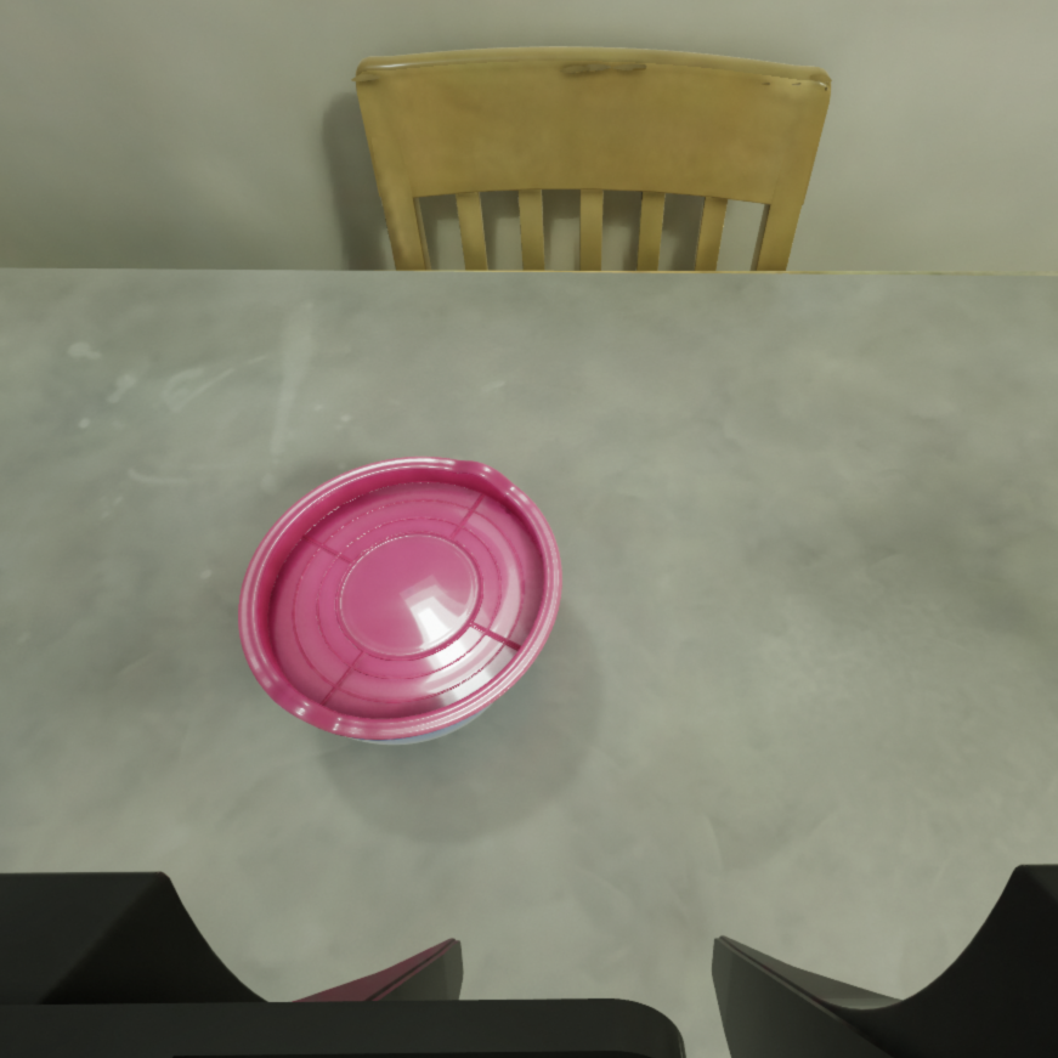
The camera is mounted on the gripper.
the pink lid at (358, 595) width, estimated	17.5cm
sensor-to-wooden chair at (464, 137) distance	55.9cm
